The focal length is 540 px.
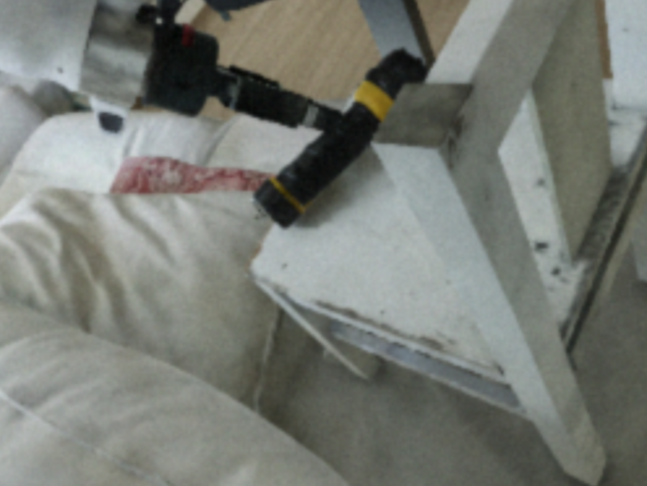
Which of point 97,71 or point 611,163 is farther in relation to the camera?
point 611,163

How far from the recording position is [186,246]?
744mm

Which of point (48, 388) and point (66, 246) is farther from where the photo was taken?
point (66, 246)

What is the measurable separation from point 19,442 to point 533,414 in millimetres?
400

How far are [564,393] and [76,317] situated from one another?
576 mm

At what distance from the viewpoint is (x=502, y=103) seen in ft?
0.760

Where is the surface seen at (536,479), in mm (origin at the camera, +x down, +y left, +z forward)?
(245, -211, 617)

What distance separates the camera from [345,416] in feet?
2.412

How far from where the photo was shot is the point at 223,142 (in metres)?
1.131

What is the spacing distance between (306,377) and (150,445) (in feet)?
1.412

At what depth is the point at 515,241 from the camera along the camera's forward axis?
267 mm

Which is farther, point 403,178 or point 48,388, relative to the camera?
point 48,388

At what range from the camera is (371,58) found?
1843mm

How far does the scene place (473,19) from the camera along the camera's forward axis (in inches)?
8.81

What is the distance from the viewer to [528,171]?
465 millimetres

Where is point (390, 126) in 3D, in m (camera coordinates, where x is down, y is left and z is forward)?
(-0.044, -0.022, 0.207)

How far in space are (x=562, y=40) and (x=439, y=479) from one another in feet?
1.685
